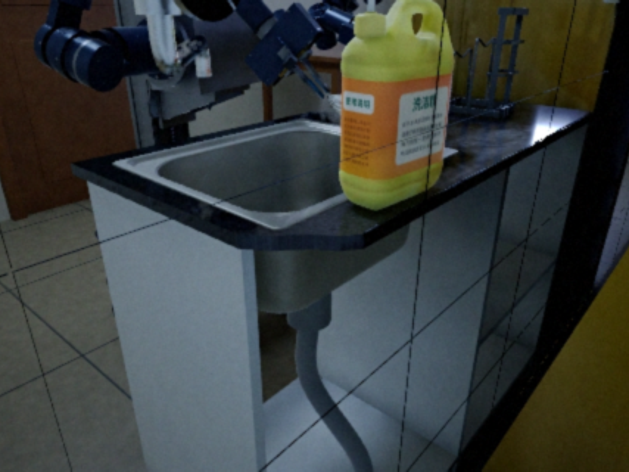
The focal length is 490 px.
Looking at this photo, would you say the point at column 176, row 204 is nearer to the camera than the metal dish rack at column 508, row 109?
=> yes
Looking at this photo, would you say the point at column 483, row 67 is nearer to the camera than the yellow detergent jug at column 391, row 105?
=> no
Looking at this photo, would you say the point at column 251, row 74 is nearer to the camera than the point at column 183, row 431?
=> no
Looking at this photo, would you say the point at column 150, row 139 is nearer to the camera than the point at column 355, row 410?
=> no
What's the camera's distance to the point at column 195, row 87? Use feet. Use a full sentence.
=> By my estimate, the point at column 195, row 87 is 4.0 ft from the camera.
